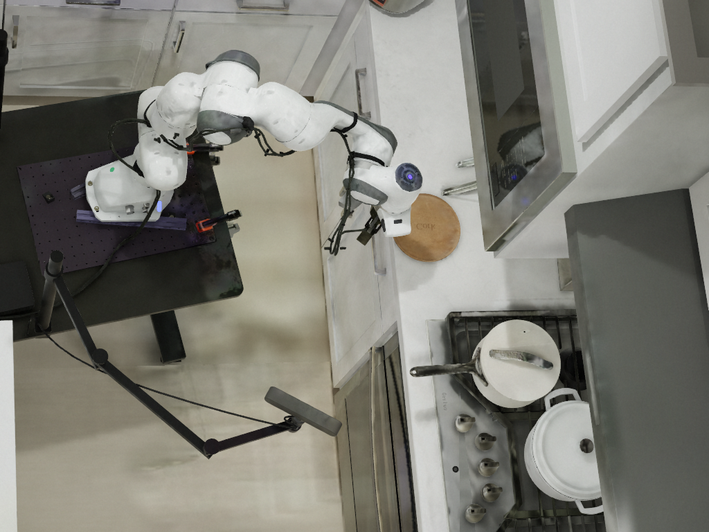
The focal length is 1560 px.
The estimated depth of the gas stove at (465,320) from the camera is 390 centimetres.
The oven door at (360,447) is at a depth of 434 centimetres.
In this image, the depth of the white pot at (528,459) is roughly 376 centimetres.
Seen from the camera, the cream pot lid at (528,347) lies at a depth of 379 centimetres.
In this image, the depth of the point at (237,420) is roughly 470 centimetres.
